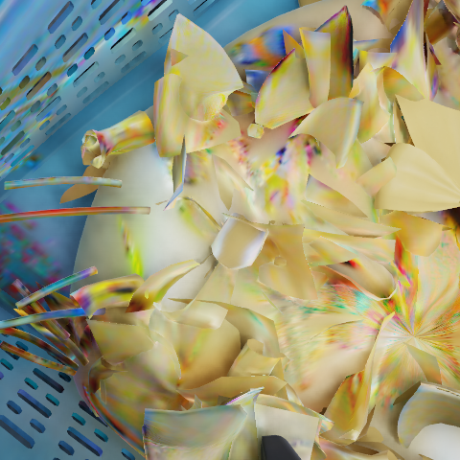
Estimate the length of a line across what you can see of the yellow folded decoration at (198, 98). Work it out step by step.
Real size ≈ 2.6 cm
Endpoints: (198, 26), (198, 150)
Size in the image = 150 - 26 = 124 px
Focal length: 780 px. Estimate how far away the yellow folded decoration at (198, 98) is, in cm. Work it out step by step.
Distance = focal length × real size / size in the image = 780 × 2.6 / 124 = 16.4 cm
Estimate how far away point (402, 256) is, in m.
0.17
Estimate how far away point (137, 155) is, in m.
0.17
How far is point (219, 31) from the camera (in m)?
0.21
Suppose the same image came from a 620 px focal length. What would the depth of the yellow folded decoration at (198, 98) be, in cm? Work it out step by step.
Distance = focal length × real size / size in the image = 620 × 2.6 / 124 = 13.0 cm
